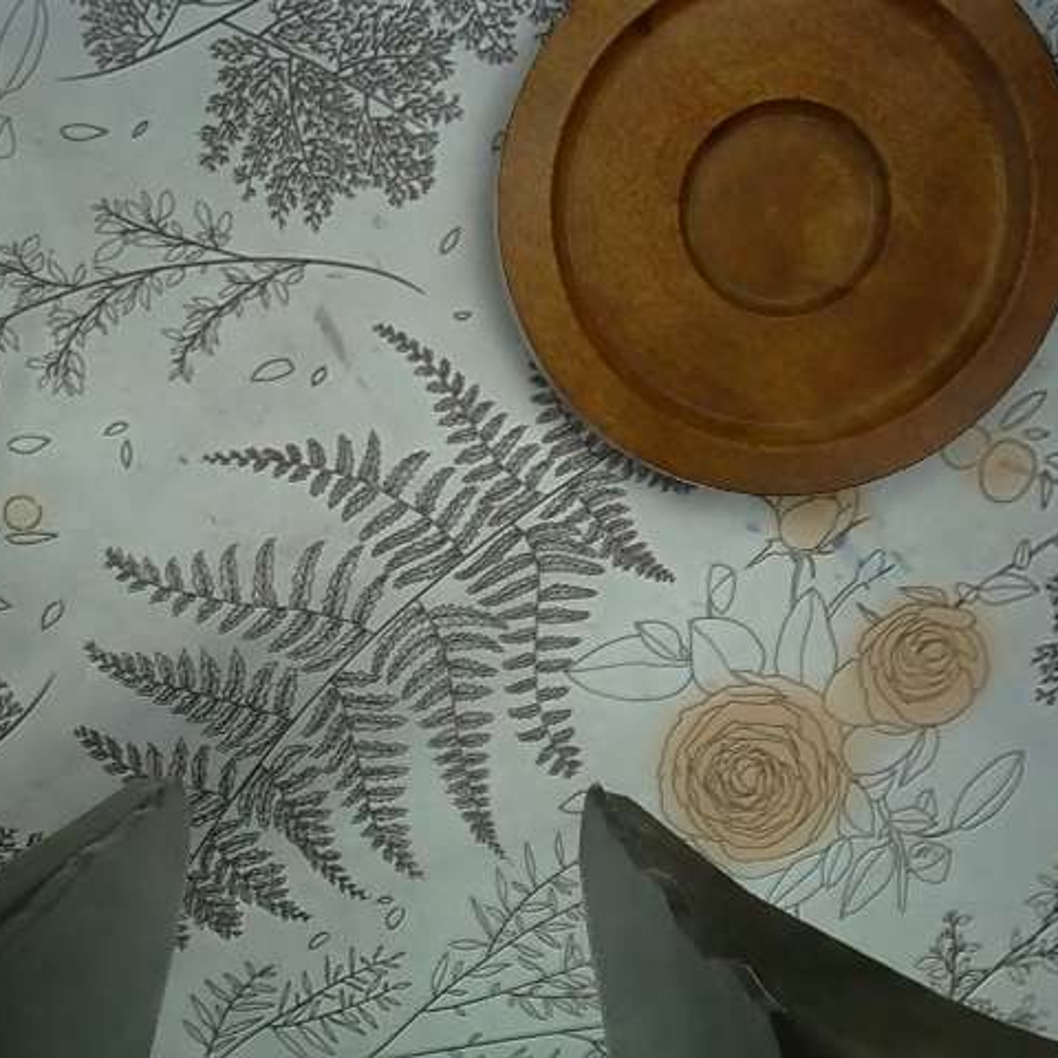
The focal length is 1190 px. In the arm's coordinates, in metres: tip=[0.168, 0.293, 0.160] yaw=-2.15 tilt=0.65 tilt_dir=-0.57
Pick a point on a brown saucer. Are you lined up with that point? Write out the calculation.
Brown saucer: pixel (915, 150)
Going straight down, the gripper lands at: (403, 618)
Gap right in the picture: about 0.098 m
Gap up in the picture: about 0.091 m
Picture right, in the arm's axes = (cos(yaw), sin(yaw)) = (cos(-2.15), sin(-2.15)) = (-0.547, -0.837)
Picture up, in the arm's axes = (-sin(yaw), cos(yaw)) = (0.837, -0.547)
Move = gap right * picture right + gap up * picture up = 0.098 * (-0.547, -0.837) + 0.091 * (0.837, -0.547) = (0.023, -0.132) m
New position = tip + move = (0.168, 0.293) + (0.023, -0.132) = (0.191, 0.161) m
Length of the move = sqrt(0.023^2 + (-0.132)^2) = 0.134 m
Lined up (within 0.02 m)? 0.134 >= 0.02, so no
